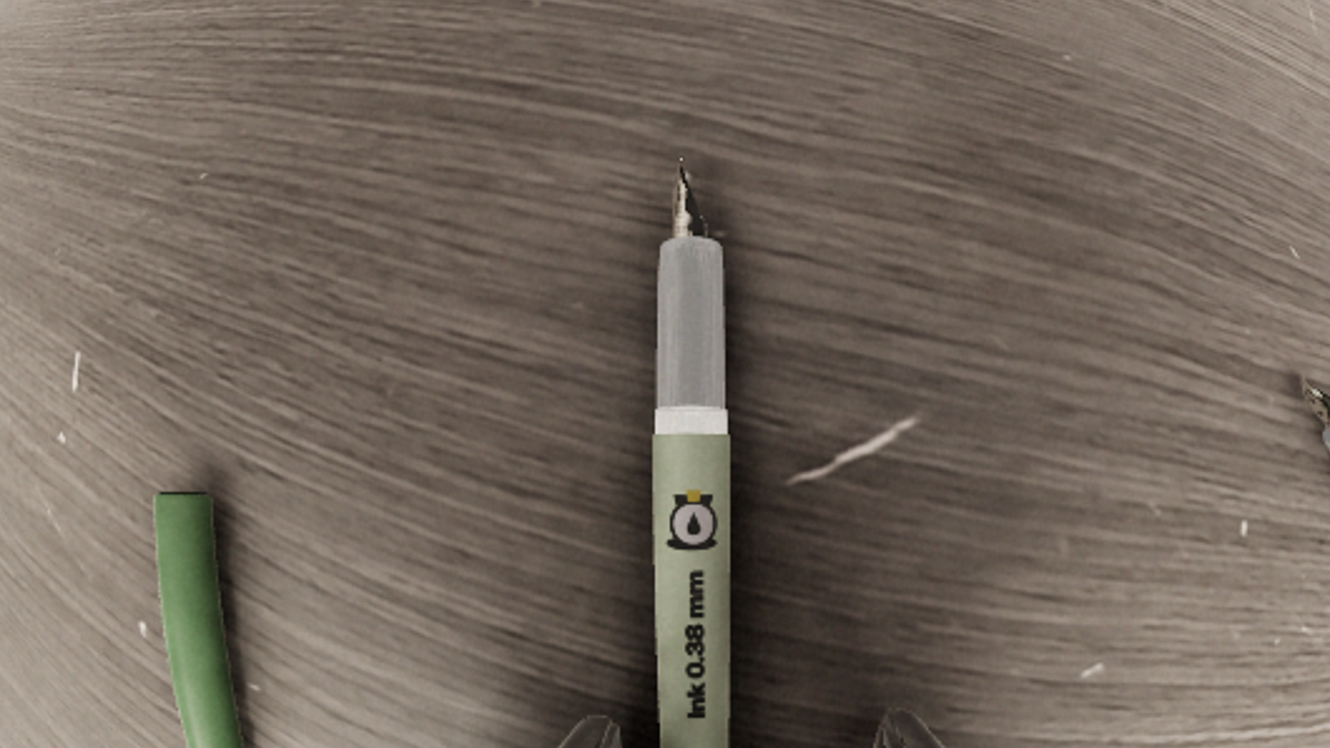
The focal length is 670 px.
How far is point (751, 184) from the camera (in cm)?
12.0
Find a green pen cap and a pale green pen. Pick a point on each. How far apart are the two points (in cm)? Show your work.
Green pen cap: pixel (196, 668), depth: about 8.8 cm
Pale green pen: pixel (703, 465), depth: about 9.7 cm
Offset in the image plane: about 10.7 cm
Depth offset = 9.7 - 8.8 = 0.9 cm
Straight-line distance = sqrt(offset in the image plane^2 + depth offset^2) = sqrt(10.7^2 + 0.9^2) = 10.7 cm
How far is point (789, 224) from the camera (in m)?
0.12
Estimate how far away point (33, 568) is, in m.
0.10
